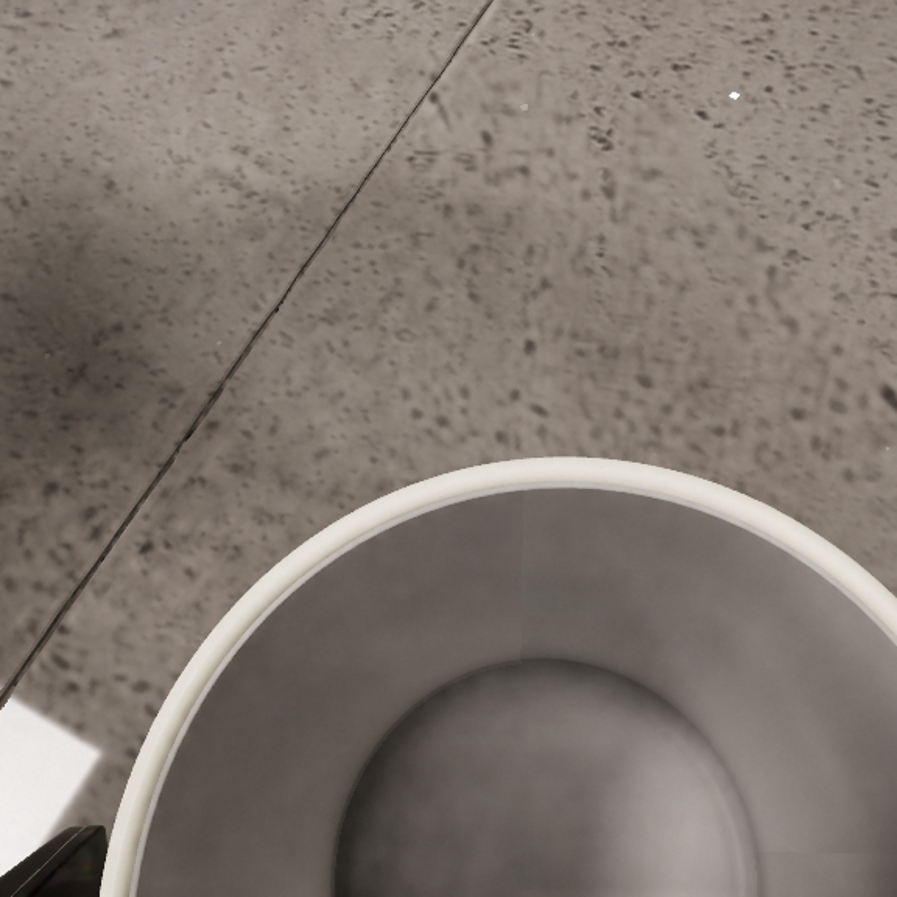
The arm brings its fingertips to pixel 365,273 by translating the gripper 3.6 cm to the left, 6.1 cm up and 12.3 cm forward.
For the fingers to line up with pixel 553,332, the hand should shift 0.5 cm to the right.
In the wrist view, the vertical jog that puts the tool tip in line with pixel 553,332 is 4.9 cm up.
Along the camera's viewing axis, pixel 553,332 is 21.7 cm out.
